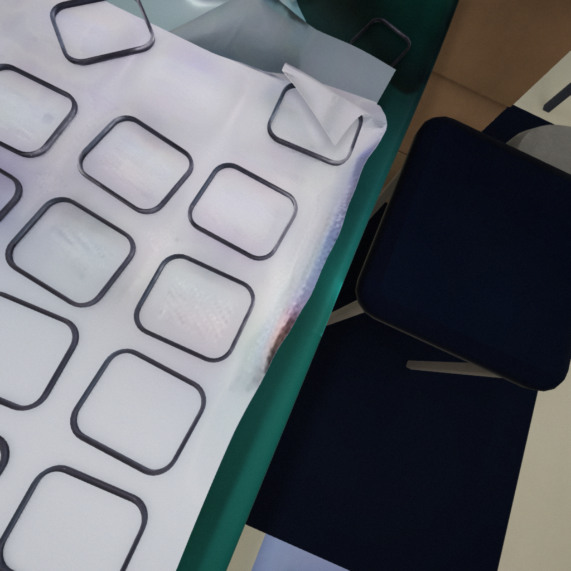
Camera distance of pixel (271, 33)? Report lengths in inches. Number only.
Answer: 8.1
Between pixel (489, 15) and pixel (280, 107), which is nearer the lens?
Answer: pixel (280, 107)
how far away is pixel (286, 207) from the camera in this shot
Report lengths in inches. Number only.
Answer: 5.9
